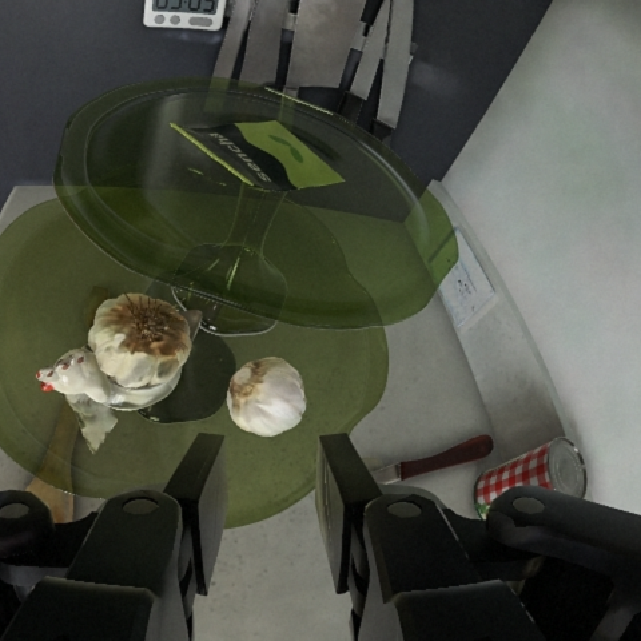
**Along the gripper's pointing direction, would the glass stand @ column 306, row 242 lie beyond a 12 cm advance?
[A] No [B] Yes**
[A] No

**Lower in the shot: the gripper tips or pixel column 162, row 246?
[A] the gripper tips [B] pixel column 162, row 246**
[A] the gripper tips

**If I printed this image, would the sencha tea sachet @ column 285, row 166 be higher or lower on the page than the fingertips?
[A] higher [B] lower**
[A] higher

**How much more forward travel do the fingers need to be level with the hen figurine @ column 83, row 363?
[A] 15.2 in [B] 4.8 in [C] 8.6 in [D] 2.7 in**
[D] 2.7 in

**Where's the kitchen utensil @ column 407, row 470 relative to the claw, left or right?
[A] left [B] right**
[B] right

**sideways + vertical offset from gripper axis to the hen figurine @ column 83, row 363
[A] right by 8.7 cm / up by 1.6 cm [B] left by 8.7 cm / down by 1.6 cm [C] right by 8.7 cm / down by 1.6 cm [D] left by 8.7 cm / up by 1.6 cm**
[D] left by 8.7 cm / up by 1.6 cm

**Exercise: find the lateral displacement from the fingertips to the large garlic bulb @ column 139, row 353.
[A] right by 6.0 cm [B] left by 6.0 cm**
[B] left by 6.0 cm

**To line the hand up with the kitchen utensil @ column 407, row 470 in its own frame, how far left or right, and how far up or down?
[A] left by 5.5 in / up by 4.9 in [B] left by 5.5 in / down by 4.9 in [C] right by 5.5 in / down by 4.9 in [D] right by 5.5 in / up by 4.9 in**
[C] right by 5.5 in / down by 4.9 in

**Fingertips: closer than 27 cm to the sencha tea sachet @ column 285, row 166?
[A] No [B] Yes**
[B] Yes

